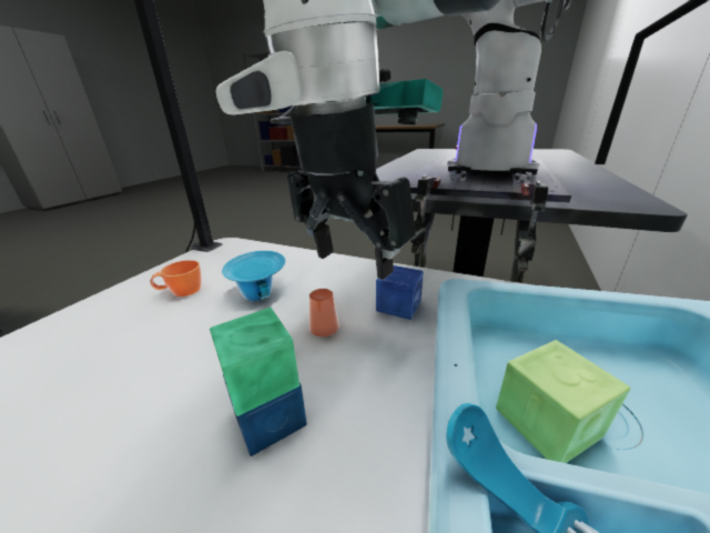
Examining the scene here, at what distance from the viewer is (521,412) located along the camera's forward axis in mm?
228

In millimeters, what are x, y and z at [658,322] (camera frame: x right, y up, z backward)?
(282, -52, -283)

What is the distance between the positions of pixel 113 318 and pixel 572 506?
0.560m

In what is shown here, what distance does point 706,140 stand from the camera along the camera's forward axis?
1017mm

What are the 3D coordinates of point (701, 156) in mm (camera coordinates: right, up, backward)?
(1168, 372, -1026)

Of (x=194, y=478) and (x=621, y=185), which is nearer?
(x=194, y=478)

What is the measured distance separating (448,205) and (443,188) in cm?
5.4

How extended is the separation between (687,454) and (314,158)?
35.3 cm

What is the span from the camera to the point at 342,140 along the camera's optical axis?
0.248 meters

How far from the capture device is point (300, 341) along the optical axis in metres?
0.395

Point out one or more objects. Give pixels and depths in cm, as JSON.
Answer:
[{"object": "dark blue block", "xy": [260, 420], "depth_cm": 25.6}, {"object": "blue scrub brush", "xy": [516, 496], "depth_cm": 14.6}, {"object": "green block", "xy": [547, 395], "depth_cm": 20.2}, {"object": "blue round dish", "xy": [240, 270], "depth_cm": 48.3}, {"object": "orange cup", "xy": [188, 274], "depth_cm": 48.5}]

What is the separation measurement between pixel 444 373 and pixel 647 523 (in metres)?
0.113

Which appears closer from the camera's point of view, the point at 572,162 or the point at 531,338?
the point at 531,338

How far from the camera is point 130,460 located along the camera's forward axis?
0.264 metres

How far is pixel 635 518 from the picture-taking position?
146 millimetres

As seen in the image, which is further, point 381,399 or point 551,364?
point 381,399

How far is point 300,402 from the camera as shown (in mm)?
272

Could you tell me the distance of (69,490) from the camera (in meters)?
0.244
